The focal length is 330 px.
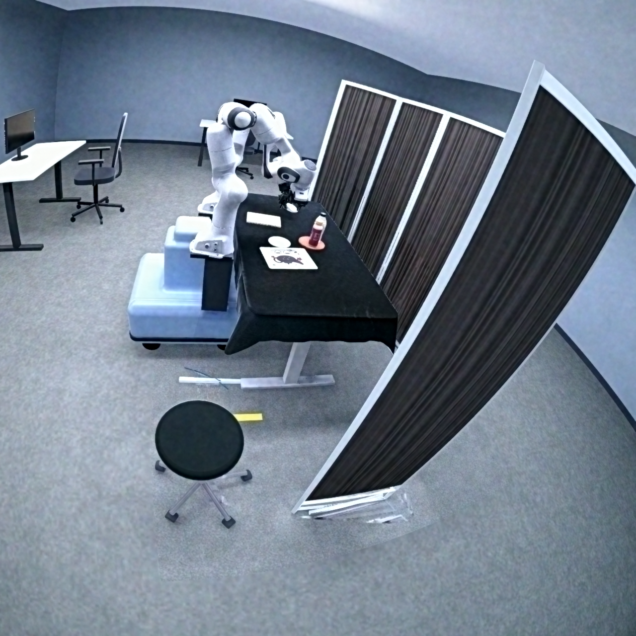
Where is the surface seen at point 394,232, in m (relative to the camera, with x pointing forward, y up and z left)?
(2.354, 0.638, -0.571)

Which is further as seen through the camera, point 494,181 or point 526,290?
point 526,290

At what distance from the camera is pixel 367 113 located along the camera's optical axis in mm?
2223

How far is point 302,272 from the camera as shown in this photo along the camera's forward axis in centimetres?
161.5

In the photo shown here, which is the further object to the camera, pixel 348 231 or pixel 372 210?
pixel 348 231

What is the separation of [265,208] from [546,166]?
1915 millimetres

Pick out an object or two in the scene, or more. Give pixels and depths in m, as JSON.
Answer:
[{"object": "folding screen", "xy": [510, 272], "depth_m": 0.614}, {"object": "stool", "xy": [204, 448], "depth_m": 0.996}]

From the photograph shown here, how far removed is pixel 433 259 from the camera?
204.2cm

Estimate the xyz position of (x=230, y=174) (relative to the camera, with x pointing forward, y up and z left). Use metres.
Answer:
(1.326, 0.636, 0.387)

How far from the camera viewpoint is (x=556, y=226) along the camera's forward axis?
1.815ft

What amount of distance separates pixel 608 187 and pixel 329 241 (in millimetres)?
1606

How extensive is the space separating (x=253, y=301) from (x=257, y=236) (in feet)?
2.005

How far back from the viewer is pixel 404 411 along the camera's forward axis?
0.894 metres

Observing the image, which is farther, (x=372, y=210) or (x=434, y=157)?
(x=372, y=210)

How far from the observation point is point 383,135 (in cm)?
228.6

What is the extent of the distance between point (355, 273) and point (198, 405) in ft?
3.488

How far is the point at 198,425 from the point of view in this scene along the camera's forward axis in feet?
3.463

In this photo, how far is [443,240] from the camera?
1948 mm
